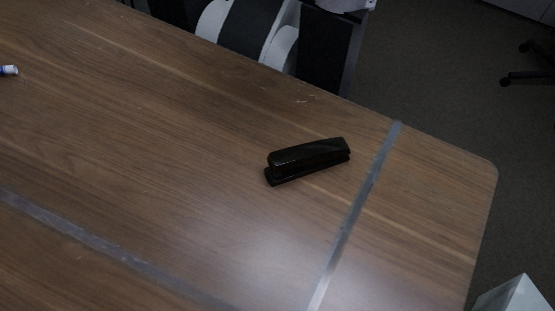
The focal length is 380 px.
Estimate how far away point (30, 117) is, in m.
0.676
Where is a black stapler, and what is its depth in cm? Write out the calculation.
Pixel: (299, 162)
Endpoints: (264, 172), (347, 144)
Size in pixels = √((347 - 264)² + (172 - 144)²) = 88 px
Physical size ≈ 15.3 cm
Depth = focal length × physical size / size in pixels = 380 × 15.3 / 88 = 66.1 cm
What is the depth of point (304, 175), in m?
0.674
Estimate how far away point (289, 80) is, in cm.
79.3
